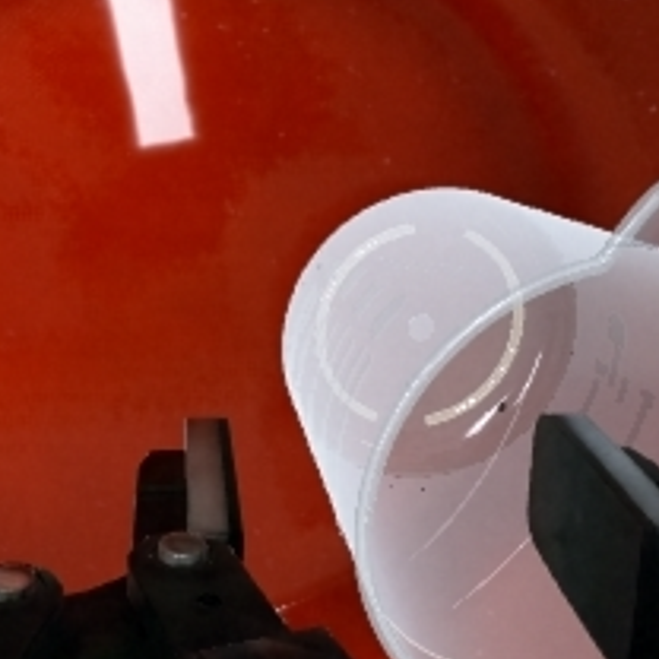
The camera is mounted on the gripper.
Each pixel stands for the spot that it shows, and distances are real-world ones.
point <609, 172> to point <565, 549> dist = 0.11 m
depth to point <584, 546> = 0.15 m
greater camera distance (point <565, 549>, point <251, 473>) = Point <251, 473>
farther from lens, point <251, 64> or point <210, 521> = Point <251, 64>
depth reading for point <609, 172> = 0.24 m
camera range to point <312, 87> = 0.23 m
